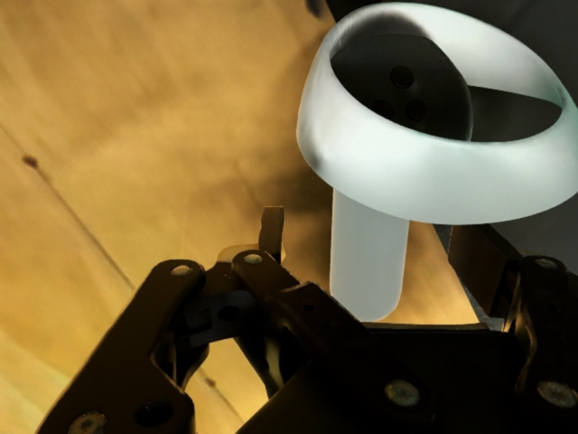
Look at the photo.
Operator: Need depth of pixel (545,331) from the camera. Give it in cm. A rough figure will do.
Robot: 9 cm.
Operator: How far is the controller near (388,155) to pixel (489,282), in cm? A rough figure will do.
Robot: 5 cm.
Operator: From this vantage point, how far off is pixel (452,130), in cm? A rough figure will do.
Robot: 15 cm.
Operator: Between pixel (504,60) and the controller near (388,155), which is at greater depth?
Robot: Pixel (504,60).
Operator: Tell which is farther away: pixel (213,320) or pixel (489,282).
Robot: Pixel (489,282).
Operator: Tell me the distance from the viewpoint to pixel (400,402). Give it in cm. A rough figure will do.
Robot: 7 cm.
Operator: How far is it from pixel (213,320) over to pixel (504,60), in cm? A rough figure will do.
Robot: 14 cm.
